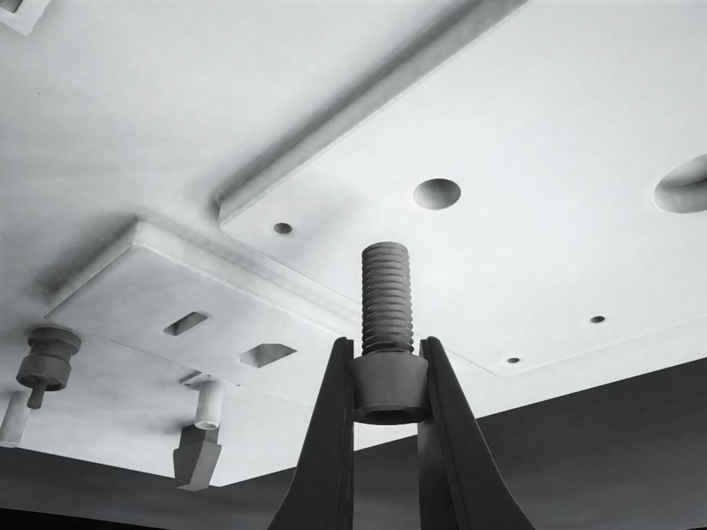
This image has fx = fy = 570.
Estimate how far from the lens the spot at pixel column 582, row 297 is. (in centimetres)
13.9 centimetres
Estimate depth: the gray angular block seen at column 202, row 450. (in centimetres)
23.2 centimetres
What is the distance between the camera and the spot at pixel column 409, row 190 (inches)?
4.2 inches
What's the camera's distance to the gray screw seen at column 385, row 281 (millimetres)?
91 millimetres
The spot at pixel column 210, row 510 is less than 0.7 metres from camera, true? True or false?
true
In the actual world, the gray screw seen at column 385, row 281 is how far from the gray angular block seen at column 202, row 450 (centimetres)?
17.2 centimetres
